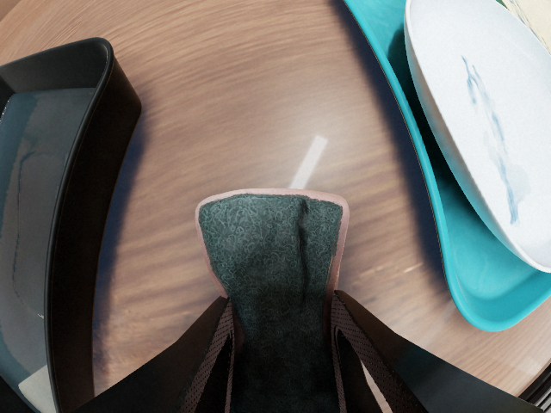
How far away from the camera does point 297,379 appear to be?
0.073 meters

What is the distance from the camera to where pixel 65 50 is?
7.5 cm

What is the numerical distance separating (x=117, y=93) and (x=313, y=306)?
112 millimetres

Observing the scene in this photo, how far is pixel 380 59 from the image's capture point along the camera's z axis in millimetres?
91

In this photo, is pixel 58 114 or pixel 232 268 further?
pixel 58 114

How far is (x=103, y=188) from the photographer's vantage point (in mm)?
95

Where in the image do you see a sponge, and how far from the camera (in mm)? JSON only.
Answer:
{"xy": [265, 283], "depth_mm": 74}

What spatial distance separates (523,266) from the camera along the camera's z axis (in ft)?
0.299

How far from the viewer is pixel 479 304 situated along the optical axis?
8.6 cm

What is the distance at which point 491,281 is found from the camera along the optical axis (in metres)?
0.092

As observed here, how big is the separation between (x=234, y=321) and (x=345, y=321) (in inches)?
1.49

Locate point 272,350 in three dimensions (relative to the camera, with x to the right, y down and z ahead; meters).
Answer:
(-0.001, 0.048, 0.074)

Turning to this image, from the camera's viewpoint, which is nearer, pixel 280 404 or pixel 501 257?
pixel 280 404

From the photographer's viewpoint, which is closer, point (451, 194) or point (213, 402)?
point (213, 402)

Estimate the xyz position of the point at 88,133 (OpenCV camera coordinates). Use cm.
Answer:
(-6.9, -2.7, 7.2)

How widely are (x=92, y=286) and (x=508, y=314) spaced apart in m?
0.209

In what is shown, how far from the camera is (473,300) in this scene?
87 mm

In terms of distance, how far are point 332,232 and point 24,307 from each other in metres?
0.188
